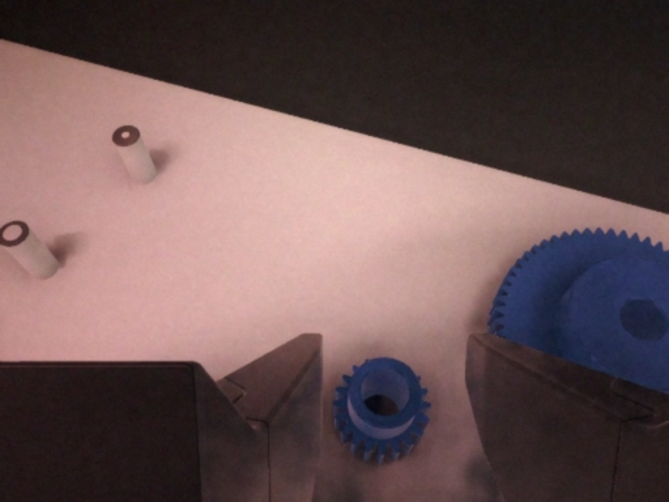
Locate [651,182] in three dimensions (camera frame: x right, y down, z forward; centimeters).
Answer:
(10.1, -2.2, 18.5)

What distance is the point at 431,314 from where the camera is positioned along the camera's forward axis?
6.10 inches

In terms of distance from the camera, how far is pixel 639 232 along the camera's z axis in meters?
0.168

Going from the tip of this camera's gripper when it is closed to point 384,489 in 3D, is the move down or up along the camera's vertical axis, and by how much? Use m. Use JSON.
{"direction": "down", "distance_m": 0.033}

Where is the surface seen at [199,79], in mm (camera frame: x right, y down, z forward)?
(-49, -62, 208)

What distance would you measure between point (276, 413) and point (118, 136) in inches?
4.80

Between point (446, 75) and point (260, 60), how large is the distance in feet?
0.221

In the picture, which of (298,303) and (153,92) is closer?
(298,303)

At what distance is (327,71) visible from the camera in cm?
20.8

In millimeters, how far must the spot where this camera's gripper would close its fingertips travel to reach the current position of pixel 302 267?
55

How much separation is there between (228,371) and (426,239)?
6.6 centimetres

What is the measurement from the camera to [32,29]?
8.58 inches

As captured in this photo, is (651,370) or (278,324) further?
(278,324)

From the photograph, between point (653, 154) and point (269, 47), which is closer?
point (653, 154)

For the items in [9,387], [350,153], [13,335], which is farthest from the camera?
[350,153]

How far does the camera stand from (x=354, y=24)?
217 mm

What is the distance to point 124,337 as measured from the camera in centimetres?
15.2

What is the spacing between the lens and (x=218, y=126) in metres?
0.189

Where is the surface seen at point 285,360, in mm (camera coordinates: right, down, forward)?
(-8, 17, 89)

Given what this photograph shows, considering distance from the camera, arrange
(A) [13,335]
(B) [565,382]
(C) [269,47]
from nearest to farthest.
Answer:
(B) [565,382] → (A) [13,335] → (C) [269,47]

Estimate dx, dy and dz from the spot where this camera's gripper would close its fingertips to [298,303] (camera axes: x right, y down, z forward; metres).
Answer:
(-0.022, -0.007, 0.042)

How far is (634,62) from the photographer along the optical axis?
0.210m

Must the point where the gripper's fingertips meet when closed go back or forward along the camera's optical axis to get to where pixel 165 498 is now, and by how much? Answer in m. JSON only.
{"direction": "back", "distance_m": 0.072}

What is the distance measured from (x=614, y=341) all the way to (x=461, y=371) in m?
0.037

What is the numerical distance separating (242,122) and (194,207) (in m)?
0.036

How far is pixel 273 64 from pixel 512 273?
0.382ft

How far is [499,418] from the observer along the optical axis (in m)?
0.093
